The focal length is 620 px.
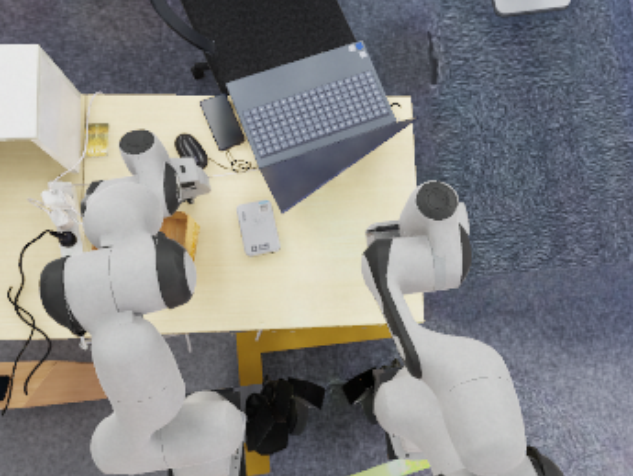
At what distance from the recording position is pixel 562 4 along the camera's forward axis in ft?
8.229

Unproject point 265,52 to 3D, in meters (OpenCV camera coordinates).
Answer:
(-0.148, -0.570, 1.983)

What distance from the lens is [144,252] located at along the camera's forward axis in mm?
969

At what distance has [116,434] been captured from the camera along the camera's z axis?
107.4 centimetres

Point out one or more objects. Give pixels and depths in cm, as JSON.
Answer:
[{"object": "card reader", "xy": [255, 238], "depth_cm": 155.3}, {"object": "white shelf", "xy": [32, 111], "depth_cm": 139.9}, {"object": "dark grey laptop", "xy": [298, 109], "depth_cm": 163.3}]

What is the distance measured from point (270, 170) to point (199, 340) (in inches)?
36.76

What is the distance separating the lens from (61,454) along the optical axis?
2.188 m

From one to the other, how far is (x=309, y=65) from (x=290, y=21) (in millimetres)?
418

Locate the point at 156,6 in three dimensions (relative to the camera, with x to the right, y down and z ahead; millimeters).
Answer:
(-421, -625, 1790)

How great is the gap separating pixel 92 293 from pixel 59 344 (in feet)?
4.786

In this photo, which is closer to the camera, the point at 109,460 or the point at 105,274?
the point at 105,274

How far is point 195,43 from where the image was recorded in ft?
5.956

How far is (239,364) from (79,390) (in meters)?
0.522

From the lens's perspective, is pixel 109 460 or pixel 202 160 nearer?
pixel 109 460

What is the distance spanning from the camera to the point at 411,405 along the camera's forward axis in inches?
42.86

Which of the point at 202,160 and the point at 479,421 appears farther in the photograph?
the point at 202,160

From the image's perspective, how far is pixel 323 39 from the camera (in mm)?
1992

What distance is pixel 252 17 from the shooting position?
2.009m
